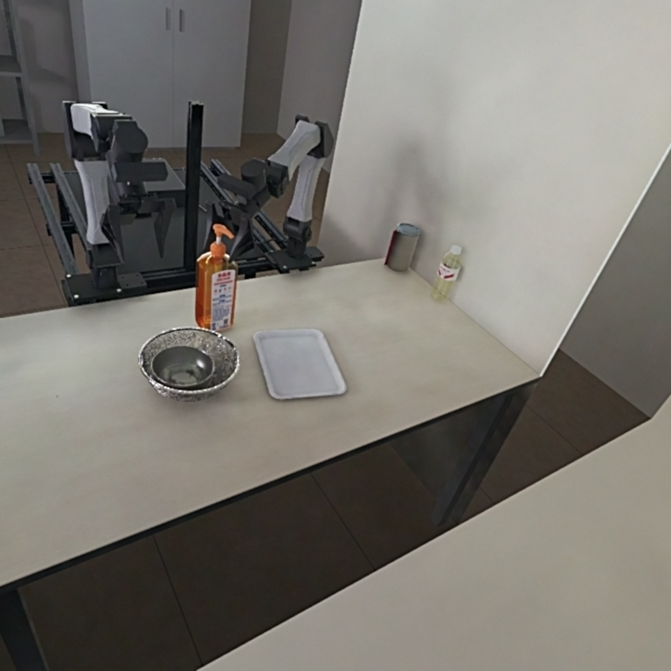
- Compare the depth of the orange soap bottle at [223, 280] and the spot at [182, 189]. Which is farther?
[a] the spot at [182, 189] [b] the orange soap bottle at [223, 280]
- [a]
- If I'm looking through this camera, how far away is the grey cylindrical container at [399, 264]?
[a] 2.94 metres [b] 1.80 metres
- [b]
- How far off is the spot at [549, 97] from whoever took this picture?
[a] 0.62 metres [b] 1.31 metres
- [b]
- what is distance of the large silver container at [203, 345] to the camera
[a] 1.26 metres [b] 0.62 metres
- [a]
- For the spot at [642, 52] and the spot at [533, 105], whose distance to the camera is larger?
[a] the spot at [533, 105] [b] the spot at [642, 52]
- [a]
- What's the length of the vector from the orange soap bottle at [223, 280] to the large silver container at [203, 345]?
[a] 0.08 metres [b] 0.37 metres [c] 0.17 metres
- [c]
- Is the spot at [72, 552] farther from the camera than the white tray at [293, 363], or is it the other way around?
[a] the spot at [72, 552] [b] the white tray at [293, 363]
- [b]
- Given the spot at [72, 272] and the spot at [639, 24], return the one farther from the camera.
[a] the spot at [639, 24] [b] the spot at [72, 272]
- [b]
